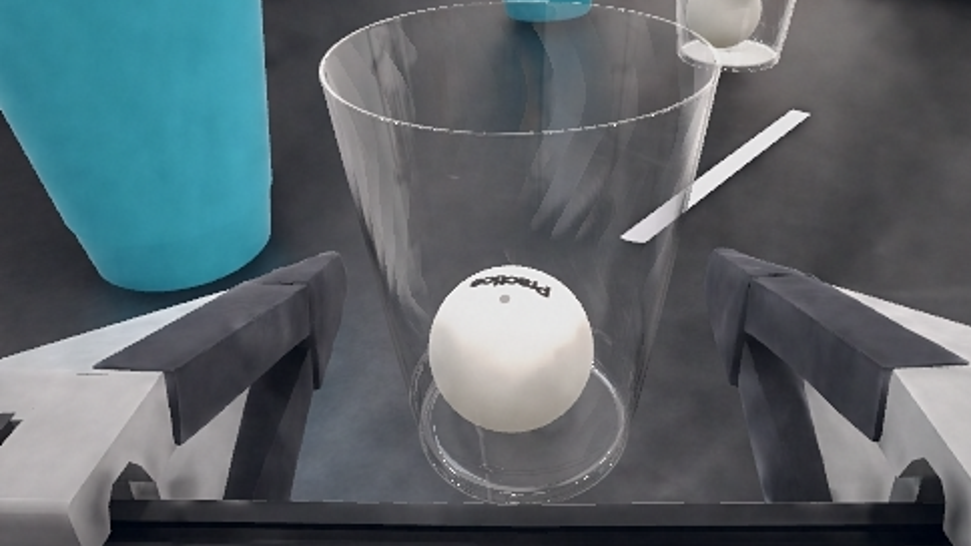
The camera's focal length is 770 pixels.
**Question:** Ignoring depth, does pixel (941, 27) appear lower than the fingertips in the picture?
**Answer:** No.

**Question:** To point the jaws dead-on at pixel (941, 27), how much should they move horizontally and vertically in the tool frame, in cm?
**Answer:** It's 25.3 cm to the right and 3.6 cm down in the gripper's frame.

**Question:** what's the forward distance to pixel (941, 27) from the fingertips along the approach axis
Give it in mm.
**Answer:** 331 mm ahead.

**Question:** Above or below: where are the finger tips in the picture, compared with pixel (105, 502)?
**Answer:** In the picture, the finger tips are above pixel (105, 502).

